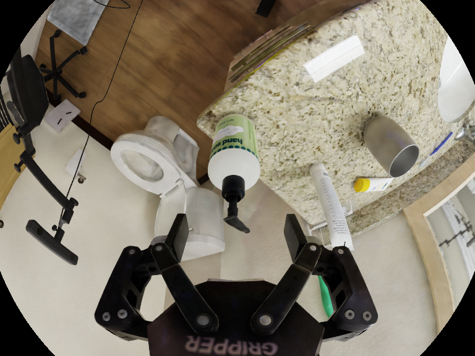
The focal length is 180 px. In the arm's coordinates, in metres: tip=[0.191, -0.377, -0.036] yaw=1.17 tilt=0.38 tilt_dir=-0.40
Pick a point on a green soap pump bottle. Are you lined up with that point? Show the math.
Green soap pump bottle: pixel (238, 135)
Where the gripper would land: (236, 166)
Error right in the image ~ 0.002 m
Error up in the image ~ 0.011 m
Image right, in the arm's axes = (cos(yaw), sin(yaw)) = (cos(1.17), sin(1.17)) = (0.390, 0.921)
Image up, in the arm's axes = (-sin(yaw), cos(yaw)) = (-0.921, 0.390)
Move = error right * image right + error up * image up = 0.002 * (0.390, 0.921) + 0.011 * (-0.921, 0.390) = (-0.009, 0.006) m
New position = tip + move = (0.191, -0.377) + (-0.009, 0.006) = (0.182, -0.371) m
Distance to move = sqrt((-0.009)**2 + 0.006**2) = 0.011 m
Lined up (within 0.02 m)? 0.011 < 0.02, so yes
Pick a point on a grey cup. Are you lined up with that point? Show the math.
Grey cup: pixel (383, 147)
Where the gripper would land: (236, 166)
Error right in the image ~ 0.251 m
Error up in the image ~ 0.008 m
Image right, in the arm's axes = (cos(yaw), sin(yaw)) = (cos(1.17), sin(1.17)) = (0.390, 0.921)
Image up, in the arm's axes = (-sin(yaw), cos(yaw)) = (-0.921, 0.390)
Move = error right * image right + error up * image up = 0.251 * (0.390, 0.921) + 0.008 * (-0.921, 0.390) = (0.091, 0.234) m
New position = tip + move = (0.191, -0.377) + (0.091, 0.234) = (0.282, -0.143) m
Distance to move = sqrt(0.091**2 + 0.234**2) = 0.251 m
Lined up (within 0.02 m)? 0.251 >= 0.02, so no
